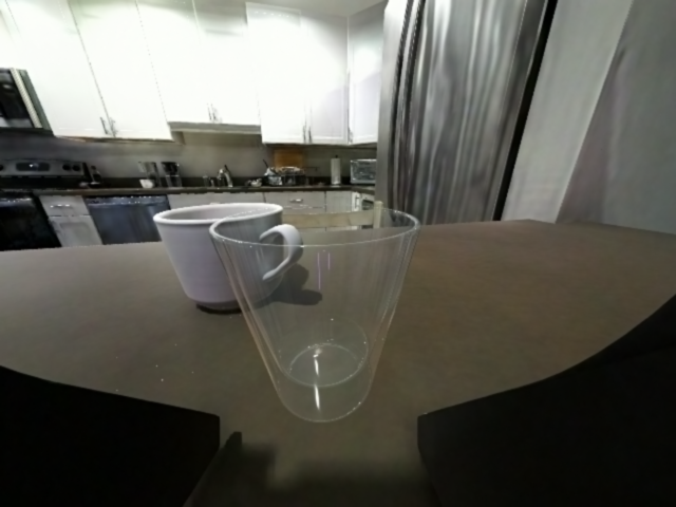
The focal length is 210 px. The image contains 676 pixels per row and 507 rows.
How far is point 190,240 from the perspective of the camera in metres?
0.131

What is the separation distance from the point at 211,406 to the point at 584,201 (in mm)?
705

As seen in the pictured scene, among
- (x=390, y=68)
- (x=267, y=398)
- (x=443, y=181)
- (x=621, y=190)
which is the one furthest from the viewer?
(x=390, y=68)

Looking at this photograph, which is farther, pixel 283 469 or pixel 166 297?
pixel 166 297

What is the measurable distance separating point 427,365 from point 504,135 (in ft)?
2.098

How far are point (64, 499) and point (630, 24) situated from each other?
2.396 ft

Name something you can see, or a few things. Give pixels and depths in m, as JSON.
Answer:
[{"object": "clear drinking glass", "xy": [326, 266], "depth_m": 0.050}]

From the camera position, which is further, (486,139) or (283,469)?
(486,139)

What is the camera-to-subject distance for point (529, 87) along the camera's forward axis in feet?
1.609

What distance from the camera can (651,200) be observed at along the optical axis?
1.604 feet

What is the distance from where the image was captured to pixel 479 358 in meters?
0.120

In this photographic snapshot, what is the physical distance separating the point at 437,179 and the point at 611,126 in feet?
1.183

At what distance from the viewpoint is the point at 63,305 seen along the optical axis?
17.4cm

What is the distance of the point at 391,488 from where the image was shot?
0.071m

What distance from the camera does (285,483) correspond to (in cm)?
7.2

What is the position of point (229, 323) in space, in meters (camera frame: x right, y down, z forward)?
(-0.078, 0.051, 0.151)

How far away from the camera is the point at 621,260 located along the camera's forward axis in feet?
0.838

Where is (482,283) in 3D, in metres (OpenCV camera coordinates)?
(0.140, 0.029, 0.204)
